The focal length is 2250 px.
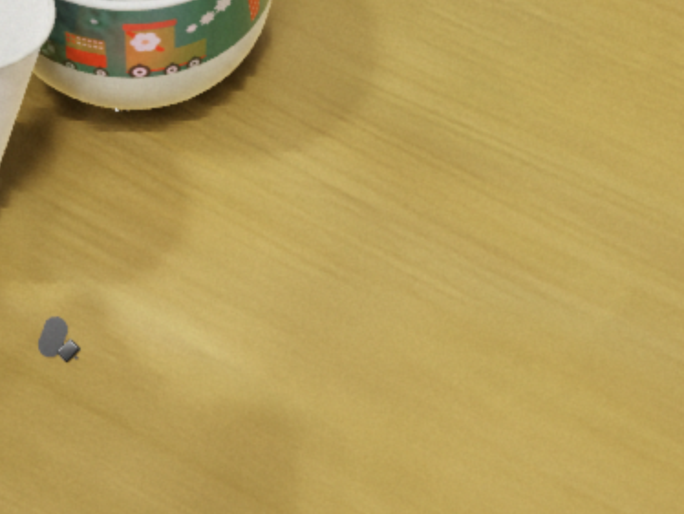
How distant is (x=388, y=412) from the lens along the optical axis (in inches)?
34.12

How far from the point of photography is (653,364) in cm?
88.5

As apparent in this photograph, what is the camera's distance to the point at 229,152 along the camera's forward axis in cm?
93.3

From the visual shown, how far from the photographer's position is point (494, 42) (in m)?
0.974

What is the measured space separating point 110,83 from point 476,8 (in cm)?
17.9

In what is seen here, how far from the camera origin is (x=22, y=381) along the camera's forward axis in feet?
2.840

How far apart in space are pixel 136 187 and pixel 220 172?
35mm

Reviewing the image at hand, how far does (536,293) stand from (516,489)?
3.51 inches

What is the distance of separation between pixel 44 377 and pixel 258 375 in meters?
0.082

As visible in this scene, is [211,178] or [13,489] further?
[211,178]

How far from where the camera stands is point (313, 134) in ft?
3.085

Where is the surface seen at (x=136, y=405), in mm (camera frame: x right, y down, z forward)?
(-79, 57, 862)

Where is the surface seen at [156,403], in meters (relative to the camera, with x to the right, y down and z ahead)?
(-0.071, 0.056, 0.863)

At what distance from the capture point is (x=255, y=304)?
891 mm

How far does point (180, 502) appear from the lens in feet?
2.756

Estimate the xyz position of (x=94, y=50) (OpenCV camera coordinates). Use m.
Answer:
(-0.097, -0.081, 0.881)

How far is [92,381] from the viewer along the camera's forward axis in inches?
34.14

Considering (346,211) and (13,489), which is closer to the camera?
(13,489)

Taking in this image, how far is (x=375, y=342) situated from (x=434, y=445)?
5.0 centimetres
